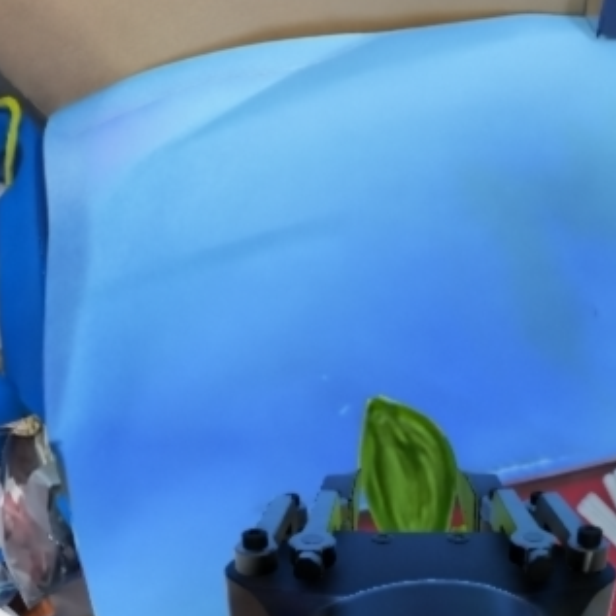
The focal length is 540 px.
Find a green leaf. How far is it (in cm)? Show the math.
Pixel: (414, 471)
Endpoints: (358, 463), (456, 463)
Span in the image = 456 − 358 = 98 px
Physical span ≈ 4.2 cm
Distance from the camera = focal length × physical span / span in the image = 540 × 4.2 / 98 = 23.1 cm
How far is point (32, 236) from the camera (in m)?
0.342
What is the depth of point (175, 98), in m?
0.316
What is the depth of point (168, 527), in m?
0.285
